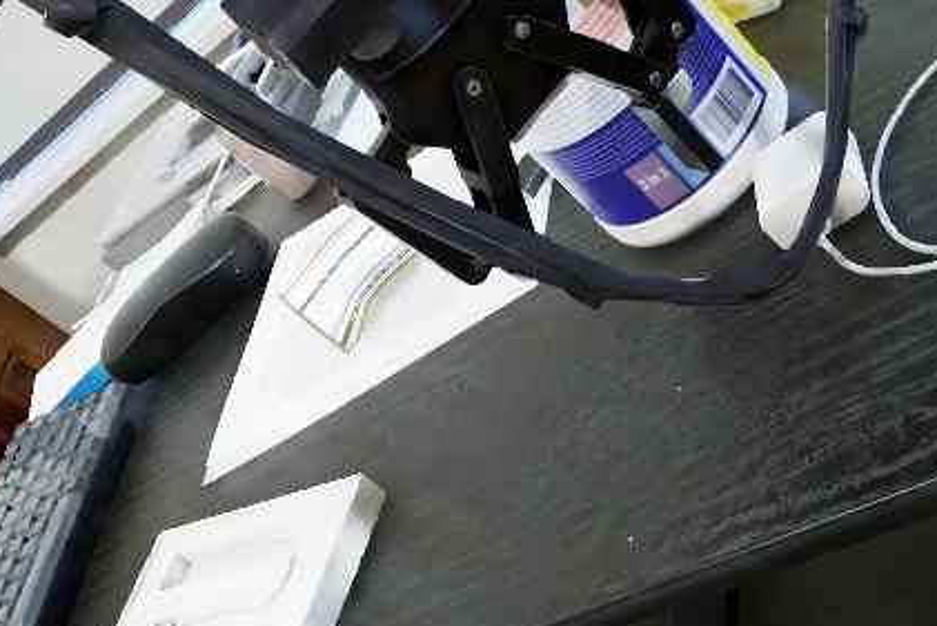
How far does the black glasses case @ column 192, row 306 extend at its longest, in millimetres? Just the number.
166
which is deeper the striped scorecard or the black glasses case @ column 192, row 306
black glasses case
